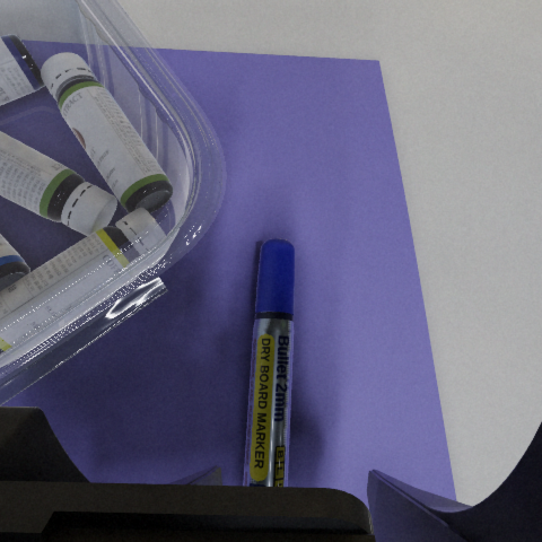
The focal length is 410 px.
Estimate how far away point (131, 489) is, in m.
0.039
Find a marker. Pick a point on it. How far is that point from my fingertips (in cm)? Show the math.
Where the fingertips would meet: at (294, 477), depth ≈ 15.0 cm
Marker: at (276, 372), depth ≈ 17.5 cm
Forward = object depth - fingertip depth = 17.5 - 15.0 = 2.5 cm
Right of the fingertips ≈ -0.8 cm
Down from the fingertips ≈ -3.3 cm
Distance = √(forward² + right² + down²) = √(2.5² + (-0.8)² + (-3.3)²) = 4.2 cm
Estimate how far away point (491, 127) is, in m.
0.258
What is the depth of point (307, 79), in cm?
23.7
